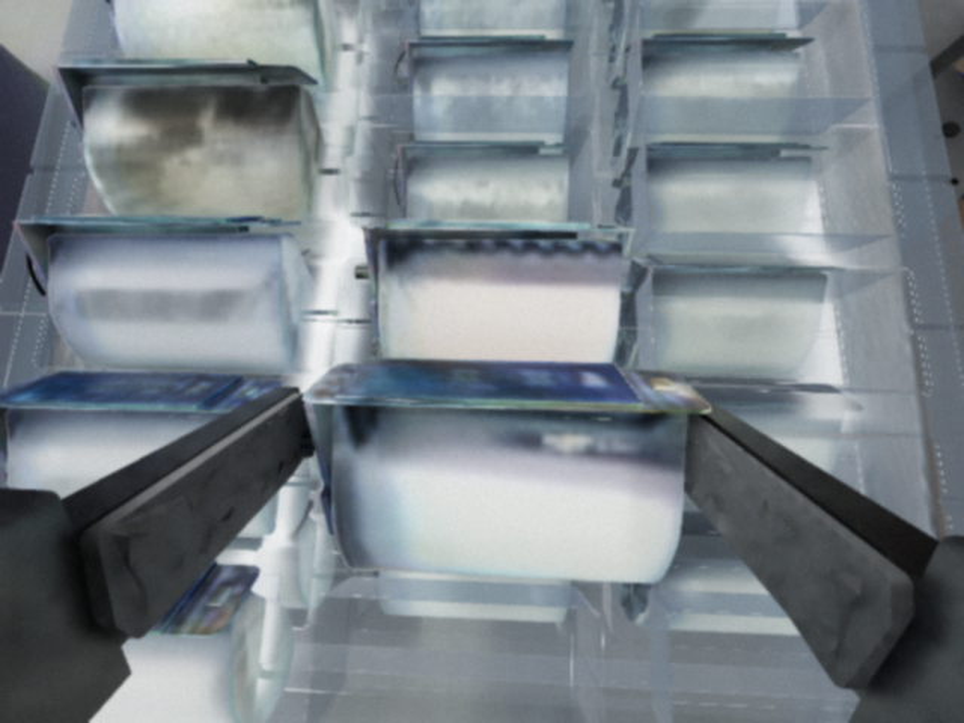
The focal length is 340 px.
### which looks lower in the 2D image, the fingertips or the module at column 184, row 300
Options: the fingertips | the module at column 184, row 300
the fingertips

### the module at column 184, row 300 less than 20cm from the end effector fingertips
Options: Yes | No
Yes

